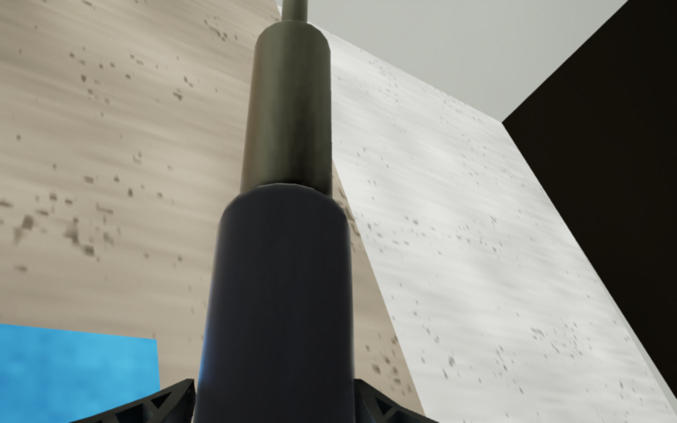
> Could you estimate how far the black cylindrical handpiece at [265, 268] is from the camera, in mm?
118 mm.
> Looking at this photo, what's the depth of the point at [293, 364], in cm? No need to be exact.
11 cm.
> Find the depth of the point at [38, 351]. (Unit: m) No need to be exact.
0.20 m.
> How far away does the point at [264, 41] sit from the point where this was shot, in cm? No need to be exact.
17 cm.
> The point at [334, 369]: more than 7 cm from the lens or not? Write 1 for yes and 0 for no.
1
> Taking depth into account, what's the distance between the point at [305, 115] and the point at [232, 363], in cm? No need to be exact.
7 cm.
